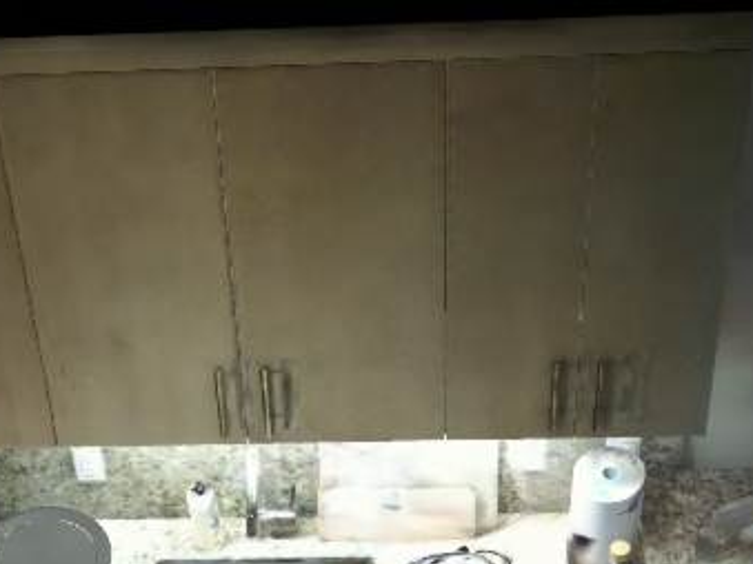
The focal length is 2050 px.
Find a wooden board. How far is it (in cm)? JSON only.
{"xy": [440, 520], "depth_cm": 482.5}
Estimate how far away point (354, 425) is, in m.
4.274
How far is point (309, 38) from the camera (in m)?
3.592
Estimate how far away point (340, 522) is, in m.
4.846
